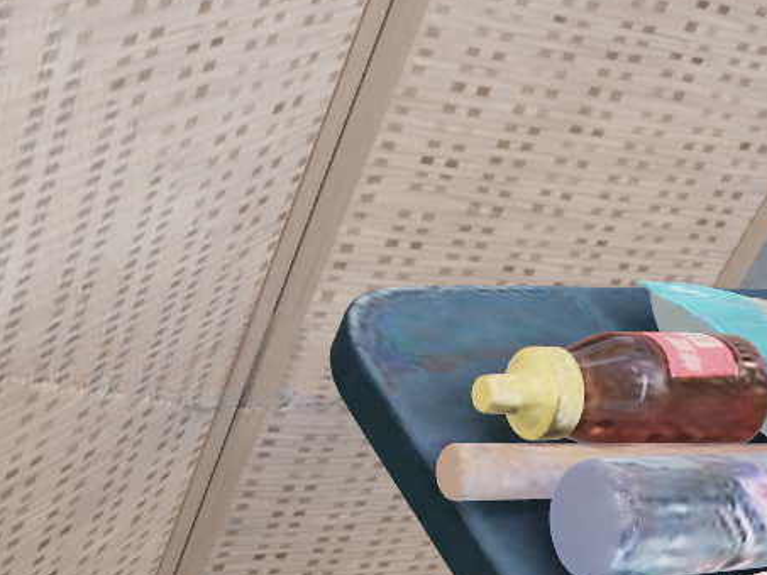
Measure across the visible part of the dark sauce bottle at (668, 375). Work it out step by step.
Actual span ~ 5.2 cm
Opposite edges: (668, 333), (668, 442)
Span in pixels = 442 - 333 = 109 px
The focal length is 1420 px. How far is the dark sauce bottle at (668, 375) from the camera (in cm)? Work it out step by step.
Depth = focal length * actual span / span in pixels = 1420 * 5.2 / 109 = 67.7 cm
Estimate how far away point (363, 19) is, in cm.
100.7
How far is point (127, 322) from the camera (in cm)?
97.5
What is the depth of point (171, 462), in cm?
119.7
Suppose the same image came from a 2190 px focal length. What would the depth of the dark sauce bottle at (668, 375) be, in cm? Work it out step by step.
Depth = focal length * actual span / span in pixels = 2190 * 5.2 / 109 = 104.5 cm
